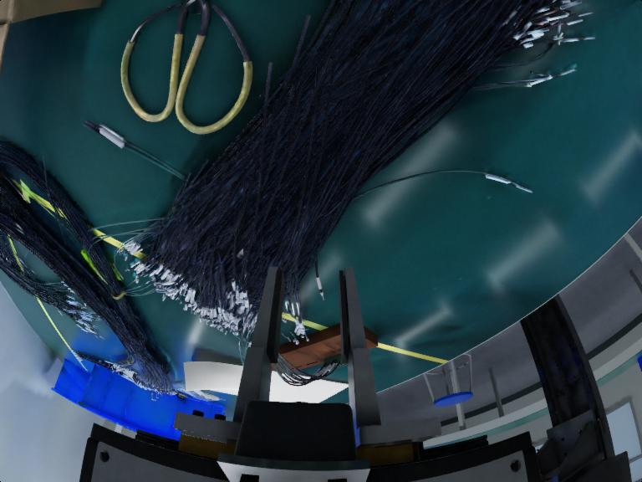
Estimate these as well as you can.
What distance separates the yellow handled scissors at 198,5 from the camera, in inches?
3.7
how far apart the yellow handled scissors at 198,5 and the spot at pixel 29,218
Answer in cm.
29.6
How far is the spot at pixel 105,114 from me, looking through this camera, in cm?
13.4
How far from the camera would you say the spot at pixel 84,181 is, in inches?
6.6
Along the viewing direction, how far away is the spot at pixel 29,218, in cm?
18.5
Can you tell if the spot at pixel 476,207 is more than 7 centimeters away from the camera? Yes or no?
yes
